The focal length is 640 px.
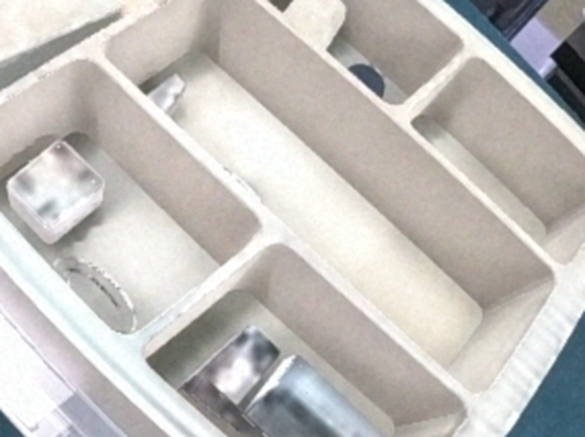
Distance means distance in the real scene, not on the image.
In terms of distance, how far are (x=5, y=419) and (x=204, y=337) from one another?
8.82 inches

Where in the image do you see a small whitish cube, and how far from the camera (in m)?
(37, 200), 0.130 m

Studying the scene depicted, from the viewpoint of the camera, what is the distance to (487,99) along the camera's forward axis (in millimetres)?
171

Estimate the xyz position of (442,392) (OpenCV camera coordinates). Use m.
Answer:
(0.031, 0.036, 0.128)

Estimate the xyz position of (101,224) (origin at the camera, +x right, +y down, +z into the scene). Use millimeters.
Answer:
(-45, 2, 147)

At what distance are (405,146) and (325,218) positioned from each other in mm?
30

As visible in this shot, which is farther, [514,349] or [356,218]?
[356,218]

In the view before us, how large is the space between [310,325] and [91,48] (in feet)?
0.253

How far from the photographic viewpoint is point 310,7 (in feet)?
0.553

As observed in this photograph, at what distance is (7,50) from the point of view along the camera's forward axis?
0.125 m

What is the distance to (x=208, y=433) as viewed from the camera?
0.351 feet

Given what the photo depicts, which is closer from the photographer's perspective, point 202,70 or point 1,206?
point 1,206

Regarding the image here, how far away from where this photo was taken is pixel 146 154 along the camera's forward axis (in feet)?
0.455

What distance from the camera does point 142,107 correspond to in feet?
0.412

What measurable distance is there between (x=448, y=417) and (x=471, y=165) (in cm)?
8.4

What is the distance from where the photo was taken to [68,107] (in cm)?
14.0

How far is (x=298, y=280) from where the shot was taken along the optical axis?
5.21 inches
